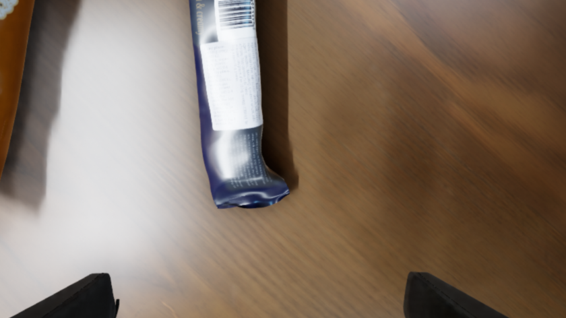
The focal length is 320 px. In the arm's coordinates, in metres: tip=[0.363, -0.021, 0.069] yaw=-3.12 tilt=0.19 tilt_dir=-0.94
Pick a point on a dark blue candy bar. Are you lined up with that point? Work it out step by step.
Dark blue candy bar: pixel (237, 116)
Going straight down, the gripper lands at: (277, 190)
Gap right in the picture ≈ -0.018 m
Gap up in the picture ≈ 0.040 m
Picture right, in the arm's axes = (cos(yaw), sin(yaw)) = (cos(-3.12), sin(-3.12)) = (-1.000, -0.022)
Picture up, in the arm's axes = (-sin(yaw), cos(yaw)) = (0.022, -1.000)
Move = gap right × picture right + gap up × picture up = -0.018 × (-1.000, -0.022) + 0.040 × (0.022, -1.000) = (0.019, -0.040) m
Target = tip + move = (0.363, -0.021) + (0.019, -0.040) = (0.382, -0.061) m
Length of the move = √(0.019² + (-0.040)²) = 0.044 m
Lined up (within 0.02 m)? 0.044 ≥ 0.02, so no
